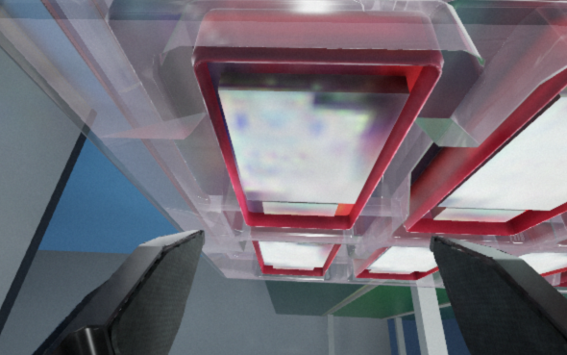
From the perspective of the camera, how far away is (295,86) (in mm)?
77

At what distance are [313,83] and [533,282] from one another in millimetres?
66

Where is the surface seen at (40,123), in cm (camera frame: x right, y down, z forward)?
(-93.9, -20.9, 114.4)

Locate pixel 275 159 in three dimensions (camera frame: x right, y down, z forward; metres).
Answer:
(-0.003, -0.007, 0.106)

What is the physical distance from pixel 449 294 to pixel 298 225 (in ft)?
0.280

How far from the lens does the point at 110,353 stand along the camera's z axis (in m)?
0.054

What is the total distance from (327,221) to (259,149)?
80 mm

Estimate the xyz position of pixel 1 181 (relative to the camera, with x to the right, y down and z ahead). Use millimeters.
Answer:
(-950, 12, 996)

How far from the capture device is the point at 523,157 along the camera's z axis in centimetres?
9.9

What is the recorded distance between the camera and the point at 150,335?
0.221 ft

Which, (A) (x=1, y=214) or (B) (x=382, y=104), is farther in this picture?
(A) (x=1, y=214)

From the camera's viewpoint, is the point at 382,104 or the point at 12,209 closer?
the point at 382,104

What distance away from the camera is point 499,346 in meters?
0.067

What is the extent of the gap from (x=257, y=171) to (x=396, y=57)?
0.210 ft

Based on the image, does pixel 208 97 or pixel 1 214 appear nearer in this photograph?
pixel 208 97

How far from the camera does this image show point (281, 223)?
0.541 ft

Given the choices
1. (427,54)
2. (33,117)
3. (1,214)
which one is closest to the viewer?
(427,54)

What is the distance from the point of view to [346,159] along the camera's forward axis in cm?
10.4

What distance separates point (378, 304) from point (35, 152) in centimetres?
168.1

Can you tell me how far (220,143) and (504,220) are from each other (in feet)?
0.477

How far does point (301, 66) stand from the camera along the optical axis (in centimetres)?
7.8

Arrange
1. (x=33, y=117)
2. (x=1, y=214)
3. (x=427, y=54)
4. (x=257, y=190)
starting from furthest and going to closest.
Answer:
(x=33, y=117) → (x=1, y=214) → (x=257, y=190) → (x=427, y=54)

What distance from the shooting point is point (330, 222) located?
0.541 ft
